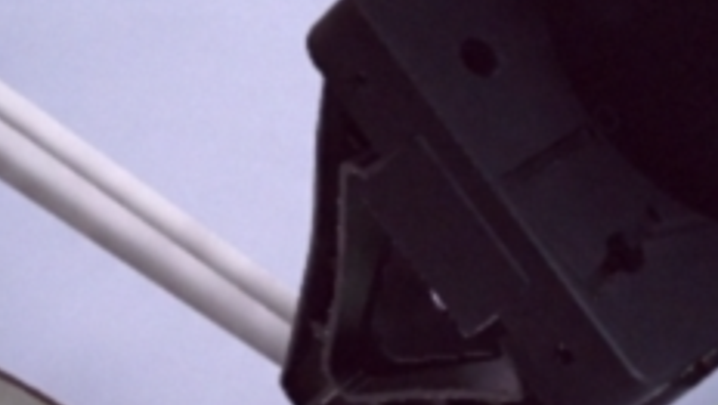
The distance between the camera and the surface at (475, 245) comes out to 16.9 inches.
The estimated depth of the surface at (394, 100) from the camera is 17.0 inches.
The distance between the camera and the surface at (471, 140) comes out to 16.8 inches.
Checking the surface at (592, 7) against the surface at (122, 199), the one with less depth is the surface at (592, 7).
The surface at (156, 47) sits 30.0 inches from the camera.
